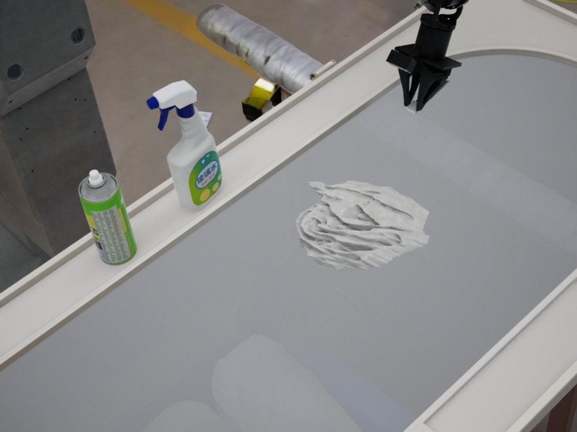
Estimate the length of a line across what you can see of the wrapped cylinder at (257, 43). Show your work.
Actual span ≈ 8.6 cm
Edge pixels: (246, 62), (267, 29)
Span in pixels = √((267 − 246)² + (62 − 29)²) = 39 px
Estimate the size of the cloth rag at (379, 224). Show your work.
Actual span ≈ 21.7 cm
Edge pixels: (296, 227), (424, 223)
Span in pixels = √((424 − 296)² + (227 − 223)²) = 128 px
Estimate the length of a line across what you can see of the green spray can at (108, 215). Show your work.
Actual span ≈ 6.4 cm
Edge pixels: (88, 223), (126, 210)
Span in pixels = √((126 − 88)² + (223 − 210)²) = 40 px
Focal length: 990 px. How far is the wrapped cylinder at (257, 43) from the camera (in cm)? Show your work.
Distance from the camera = focal length × actual span / span in pixels = 990 × 8.6 / 39 = 218.3 cm
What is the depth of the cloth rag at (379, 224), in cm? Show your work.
Distance from the camera = focal length × actual span / span in pixels = 990 × 21.7 / 128 = 167.8 cm
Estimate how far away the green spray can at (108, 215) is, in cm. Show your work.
Distance from the camera = focal length × actual span / span in pixels = 990 × 6.4 / 40 = 158.4 cm
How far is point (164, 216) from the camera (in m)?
1.727
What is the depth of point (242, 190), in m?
1.741
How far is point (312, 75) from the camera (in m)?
1.924
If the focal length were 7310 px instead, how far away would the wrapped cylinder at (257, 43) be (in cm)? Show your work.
Distance from the camera = focal length × actual span / span in pixels = 7310 × 8.6 / 39 = 1611.9 cm
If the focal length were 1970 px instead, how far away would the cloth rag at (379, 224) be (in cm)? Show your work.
Distance from the camera = focal length × actual span / span in pixels = 1970 × 21.7 / 128 = 334.0 cm
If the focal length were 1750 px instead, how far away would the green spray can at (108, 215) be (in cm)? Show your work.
Distance from the camera = focal length × actual span / span in pixels = 1750 × 6.4 / 40 = 280.0 cm
